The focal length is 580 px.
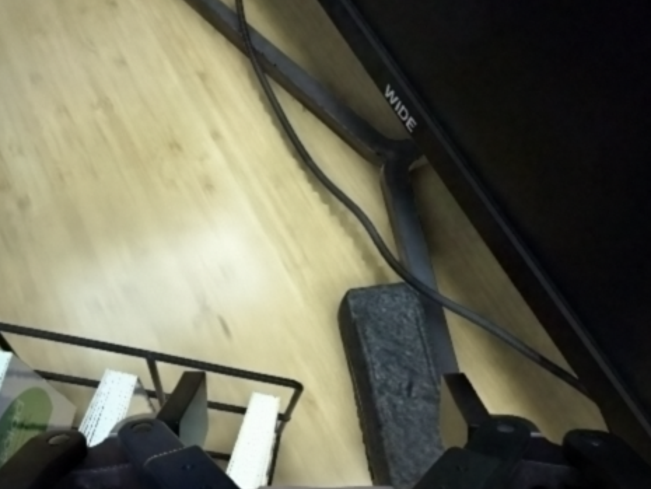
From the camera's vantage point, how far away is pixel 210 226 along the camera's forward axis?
40.1cm

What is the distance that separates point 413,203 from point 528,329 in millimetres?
118

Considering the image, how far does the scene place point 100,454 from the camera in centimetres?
13.7

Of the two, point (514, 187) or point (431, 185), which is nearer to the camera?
point (514, 187)

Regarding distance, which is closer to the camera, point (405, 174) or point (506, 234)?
point (506, 234)

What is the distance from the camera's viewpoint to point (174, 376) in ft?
1.141

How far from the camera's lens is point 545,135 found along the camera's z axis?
11.63 inches

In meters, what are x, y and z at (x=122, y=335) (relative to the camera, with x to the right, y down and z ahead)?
(-0.126, 0.056, 0.355)

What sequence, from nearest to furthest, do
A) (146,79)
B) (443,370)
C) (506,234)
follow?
(506,234) < (443,370) < (146,79)

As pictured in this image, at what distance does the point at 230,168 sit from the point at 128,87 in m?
0.105

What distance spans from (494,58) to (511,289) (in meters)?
0.171

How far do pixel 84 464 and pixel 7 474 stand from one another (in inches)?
0.70

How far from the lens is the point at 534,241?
31.7 cm

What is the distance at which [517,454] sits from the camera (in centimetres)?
12.9

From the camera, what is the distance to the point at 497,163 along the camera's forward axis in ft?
1.064

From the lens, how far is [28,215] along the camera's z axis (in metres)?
0.384

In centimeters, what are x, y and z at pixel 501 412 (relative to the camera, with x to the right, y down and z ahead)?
(11.3, 10.8, 36.8)
